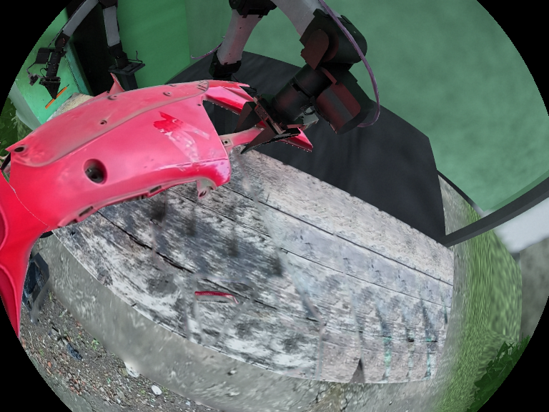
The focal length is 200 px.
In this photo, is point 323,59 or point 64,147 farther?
point 323,59

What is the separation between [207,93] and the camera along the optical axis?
35.6 cm

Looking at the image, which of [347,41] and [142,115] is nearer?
[347,41]

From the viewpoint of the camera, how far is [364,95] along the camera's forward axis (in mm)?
228

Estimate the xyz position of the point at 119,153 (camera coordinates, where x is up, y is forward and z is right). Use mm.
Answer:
(60, 174, -177)

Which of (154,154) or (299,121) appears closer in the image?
(154,154)

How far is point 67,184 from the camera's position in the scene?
11.7 cm

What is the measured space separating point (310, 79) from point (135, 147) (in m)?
0.258

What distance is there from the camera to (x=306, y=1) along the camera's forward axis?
0.551ft

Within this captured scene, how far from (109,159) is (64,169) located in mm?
56

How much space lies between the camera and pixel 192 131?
275 mm

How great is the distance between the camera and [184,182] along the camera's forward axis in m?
0.255

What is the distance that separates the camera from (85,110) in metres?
0.157

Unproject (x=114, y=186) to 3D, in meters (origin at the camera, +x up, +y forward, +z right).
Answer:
(0.022, 0.173, -0.180)

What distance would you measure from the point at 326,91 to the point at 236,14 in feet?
0.977

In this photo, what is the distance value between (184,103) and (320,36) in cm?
24.9

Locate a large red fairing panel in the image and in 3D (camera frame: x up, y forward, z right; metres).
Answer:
(115, 137), at (0.081, 0.173, -0.189)

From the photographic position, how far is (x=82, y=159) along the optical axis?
134 mm
